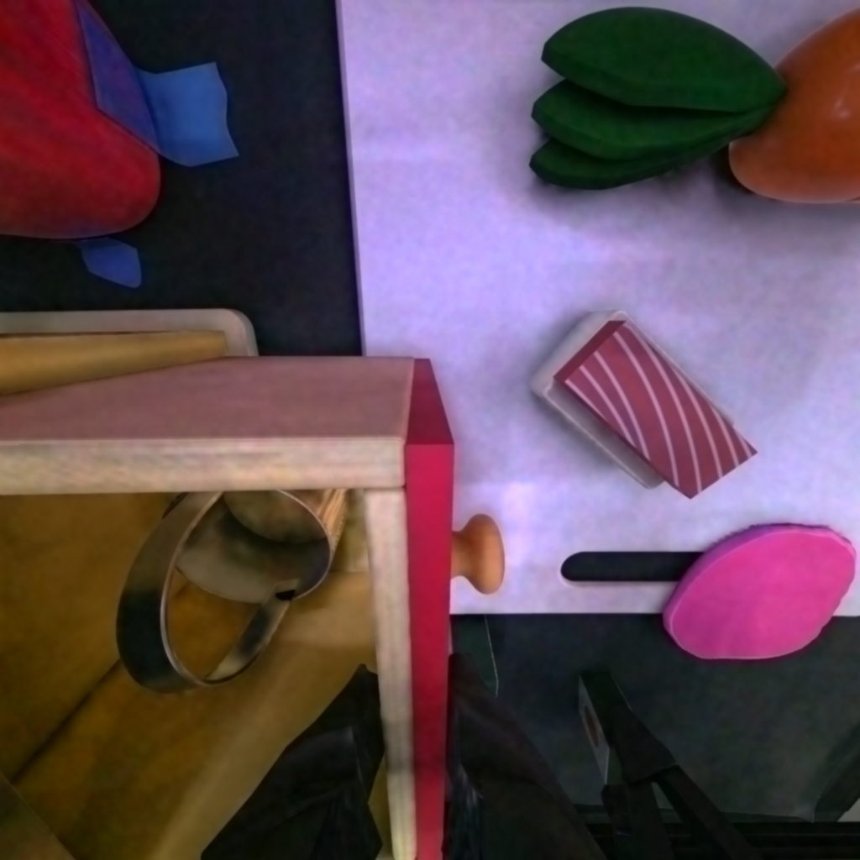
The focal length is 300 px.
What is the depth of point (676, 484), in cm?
10.6
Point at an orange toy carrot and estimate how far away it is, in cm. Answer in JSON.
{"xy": [689, 80], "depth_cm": 7.2}
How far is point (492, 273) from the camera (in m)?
0.112
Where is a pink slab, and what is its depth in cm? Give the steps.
Pixel: (799, 564)
Edges: (673, 590), (848, 590)
Size in the image = 848 - 673 = 175 px
Actual size ~ 8.9 cm
Depth = focal length * actual size / size in the image = 300 * 8.9 / 175 = 15.3 cm
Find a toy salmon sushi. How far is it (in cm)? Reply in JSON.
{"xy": [617, 379], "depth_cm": 9.3}
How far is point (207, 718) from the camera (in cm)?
9.8
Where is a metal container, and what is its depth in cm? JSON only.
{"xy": [240, 560], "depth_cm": 12.8}
